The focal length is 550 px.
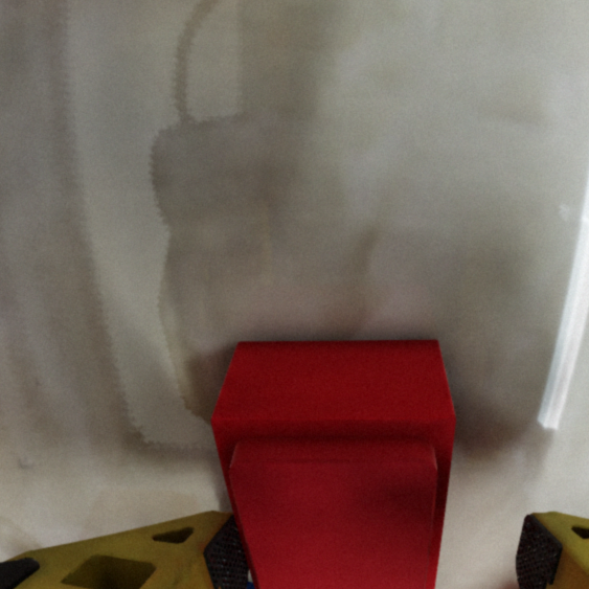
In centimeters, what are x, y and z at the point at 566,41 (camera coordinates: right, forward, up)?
(3.5, 6.1, 3.4)

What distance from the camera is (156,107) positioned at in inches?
2.83

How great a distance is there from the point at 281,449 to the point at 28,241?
0.175ft

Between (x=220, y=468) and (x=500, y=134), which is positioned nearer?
(x=500, y=134)

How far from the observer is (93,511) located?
0.112 metres

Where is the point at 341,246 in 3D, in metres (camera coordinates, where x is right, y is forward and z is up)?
(0.007, 0.078, 0.007)

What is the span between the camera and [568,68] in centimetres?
6.2

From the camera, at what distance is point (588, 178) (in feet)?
0.225

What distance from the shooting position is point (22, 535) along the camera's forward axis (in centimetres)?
12.1

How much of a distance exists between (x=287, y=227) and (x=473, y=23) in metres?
0.038

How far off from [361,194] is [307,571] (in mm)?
56

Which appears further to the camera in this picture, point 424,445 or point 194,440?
point 194,440

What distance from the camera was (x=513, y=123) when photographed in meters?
0.067

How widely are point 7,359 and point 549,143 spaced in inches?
3.90

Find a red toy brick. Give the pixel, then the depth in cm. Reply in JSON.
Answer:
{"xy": [306, 446], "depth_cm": 6.7}

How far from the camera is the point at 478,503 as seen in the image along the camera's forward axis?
99 mm

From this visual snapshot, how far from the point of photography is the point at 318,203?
7.6 cm
